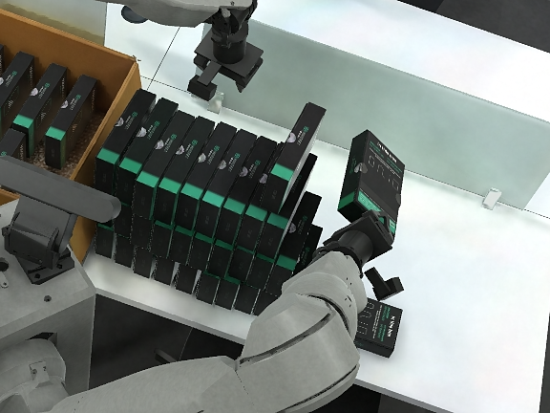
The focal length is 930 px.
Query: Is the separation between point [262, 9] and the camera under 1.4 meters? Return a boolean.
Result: false
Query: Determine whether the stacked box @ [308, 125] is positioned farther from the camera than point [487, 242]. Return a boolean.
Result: false
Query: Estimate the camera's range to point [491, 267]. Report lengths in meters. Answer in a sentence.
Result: That's 2.19 meters.
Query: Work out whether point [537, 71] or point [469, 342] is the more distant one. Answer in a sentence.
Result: My answer is point [537, 71].
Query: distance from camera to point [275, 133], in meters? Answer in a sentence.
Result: I'd estimate 2.30 meters.
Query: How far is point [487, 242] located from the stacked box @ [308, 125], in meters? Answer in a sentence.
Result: My estimate is 0.69 meters.
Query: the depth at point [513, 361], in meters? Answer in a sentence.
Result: The camera is 2.05 meters from point [513, 361].
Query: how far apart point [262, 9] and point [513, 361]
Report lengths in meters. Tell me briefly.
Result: Around 1.16 meters, point to point.
